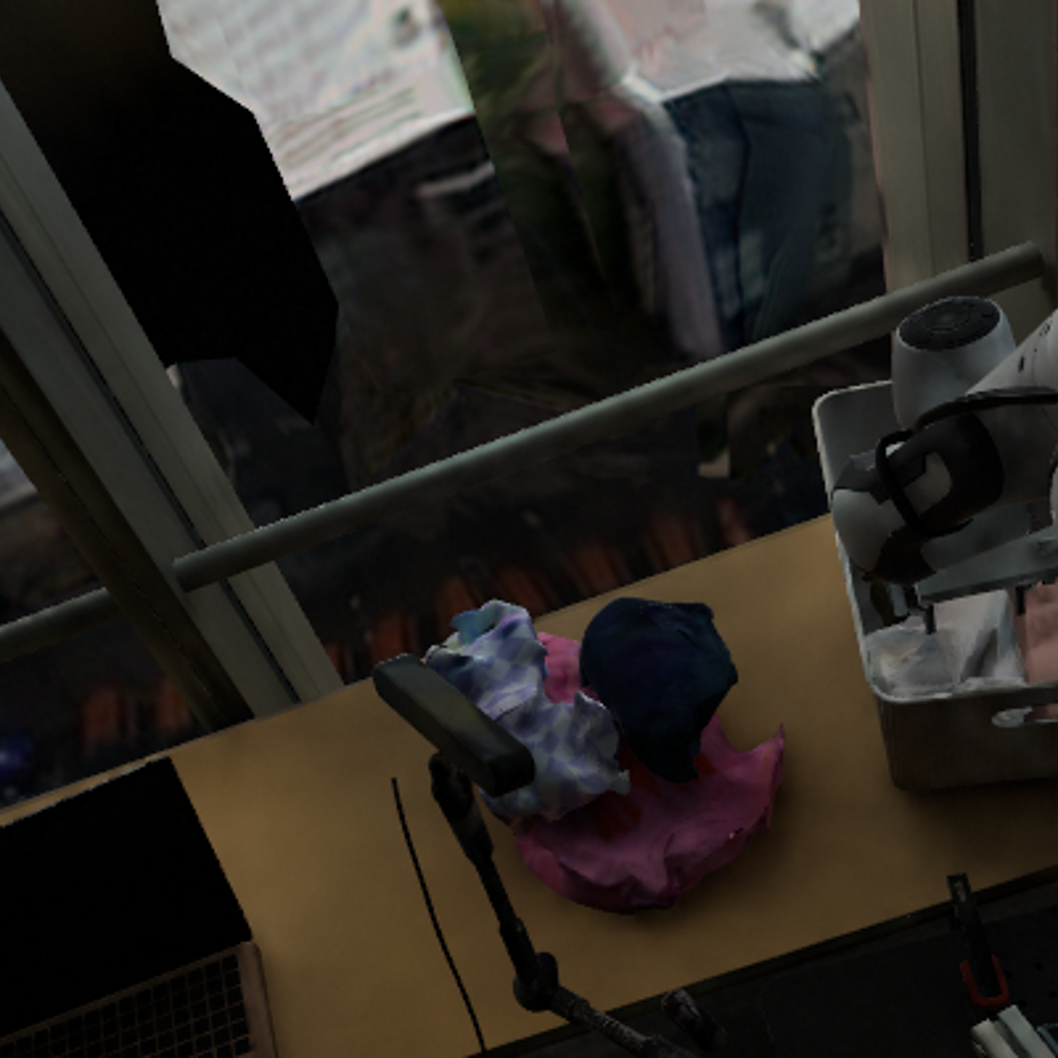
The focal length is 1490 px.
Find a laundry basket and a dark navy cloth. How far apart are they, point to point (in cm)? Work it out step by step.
Laundry basket: at (913, 749), depth ≈ 129.9 cm
Dark navy cloth: at (628, 649), depth ≈ 140.2 cm
Gap across the image ≈ 24.5 cm
Depth gap = 140.2 - 129.9 = 10.3 cm
Total distance = √(gap across the image² + depth gap²) = √(24.5² + 10.3²) = 26.6 cm
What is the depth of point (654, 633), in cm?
140.4
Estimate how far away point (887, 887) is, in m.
1.303
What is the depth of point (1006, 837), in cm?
129.8
